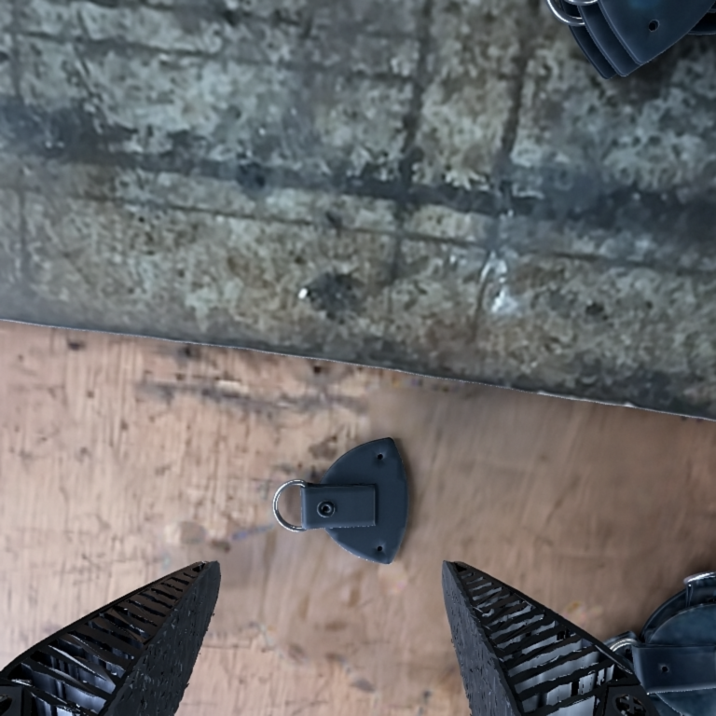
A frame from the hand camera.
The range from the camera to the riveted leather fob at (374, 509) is 17.6cm.
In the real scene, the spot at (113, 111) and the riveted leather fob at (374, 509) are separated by 15.7cm, point to point.
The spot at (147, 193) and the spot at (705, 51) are 16.6cm apart.
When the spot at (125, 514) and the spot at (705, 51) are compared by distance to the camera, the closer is the spot at (705, 51).
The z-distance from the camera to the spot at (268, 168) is 13.9cm.
